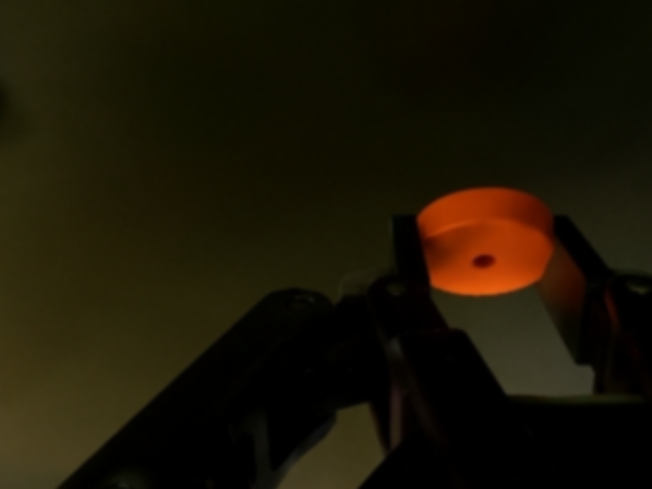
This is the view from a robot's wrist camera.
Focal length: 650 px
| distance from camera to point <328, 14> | 14.5 cm |
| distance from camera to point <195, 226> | 23.2 cm |
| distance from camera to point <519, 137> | 18.3 cm |
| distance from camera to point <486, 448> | 8.0 cm |
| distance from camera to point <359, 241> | 24.1 cm |
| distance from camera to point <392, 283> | 12.7 cm |
